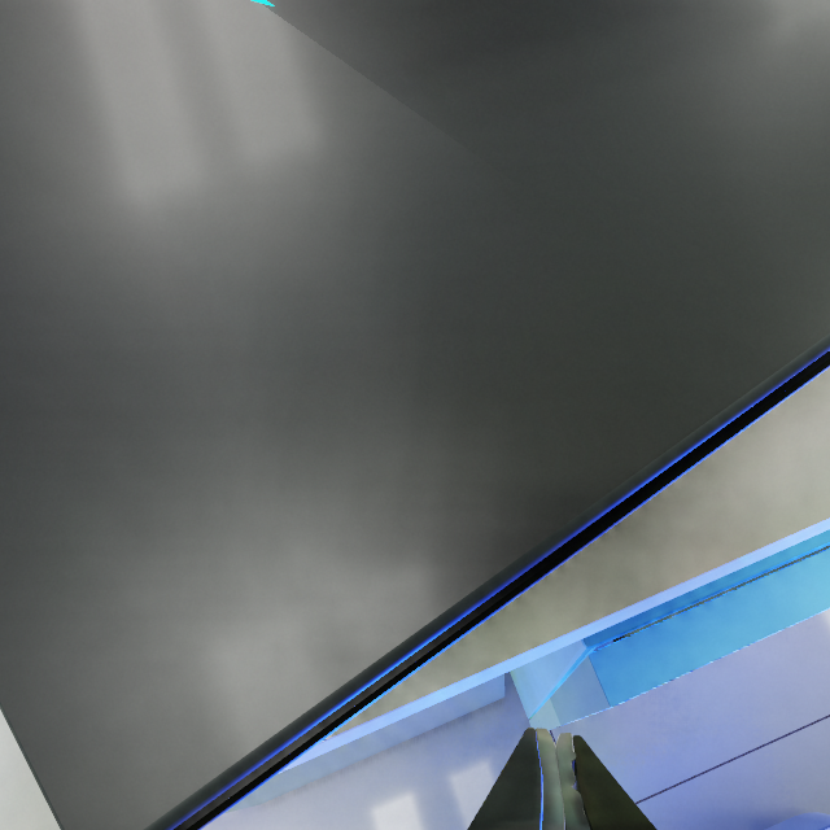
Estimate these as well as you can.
remaining stroke from fingertips to point (284, 173) (millimeters) = 30
point (536, 99) distance (gripper tips) (millimeters) = 89
point (284, 173) left/right of gripper = left
wrist-cam vertical offset from the tool axis to point (284, 173) (millimeters) = 69 up
